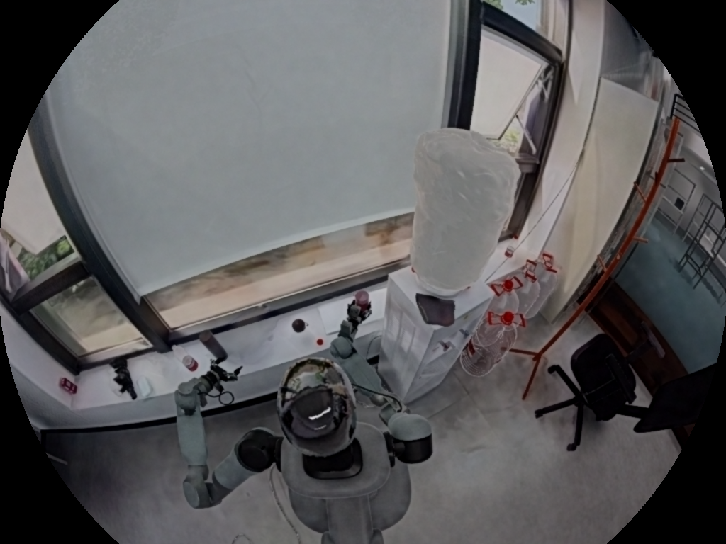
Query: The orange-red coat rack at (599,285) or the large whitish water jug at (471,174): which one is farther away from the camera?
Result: The orange-red coat rack, it's more distant.
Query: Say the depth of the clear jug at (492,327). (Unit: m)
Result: 1.199 m.
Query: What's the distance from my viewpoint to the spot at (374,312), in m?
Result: 1.329 m.
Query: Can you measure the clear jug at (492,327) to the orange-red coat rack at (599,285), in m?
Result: Roughly 0.626 m.
